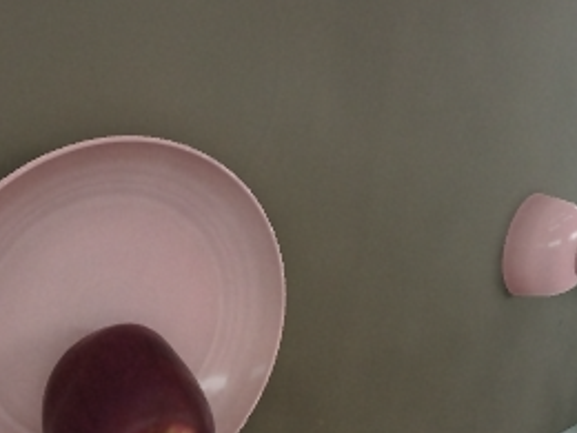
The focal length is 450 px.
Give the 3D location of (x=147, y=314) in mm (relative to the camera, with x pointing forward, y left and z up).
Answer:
(239, 82, -55)

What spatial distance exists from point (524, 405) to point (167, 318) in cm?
60.2

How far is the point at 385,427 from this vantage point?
439 mm

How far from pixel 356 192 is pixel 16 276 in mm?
249

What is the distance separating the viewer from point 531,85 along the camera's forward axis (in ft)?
1.76

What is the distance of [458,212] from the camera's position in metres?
0.47

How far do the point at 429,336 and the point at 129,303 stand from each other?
33.0 centimetres

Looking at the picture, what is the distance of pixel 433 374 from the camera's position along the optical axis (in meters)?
0.49

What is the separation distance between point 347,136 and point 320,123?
0.03 meters

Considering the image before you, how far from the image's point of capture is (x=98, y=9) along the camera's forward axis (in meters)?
0.21

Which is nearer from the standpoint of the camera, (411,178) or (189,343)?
(189,343)

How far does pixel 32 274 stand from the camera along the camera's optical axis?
7.54 inches

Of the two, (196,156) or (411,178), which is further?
(411,178)

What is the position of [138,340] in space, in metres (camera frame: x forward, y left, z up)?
(0.183, 0.067, -0.054)

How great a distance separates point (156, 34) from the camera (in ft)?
0.75

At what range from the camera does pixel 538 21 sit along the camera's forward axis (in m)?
0.53
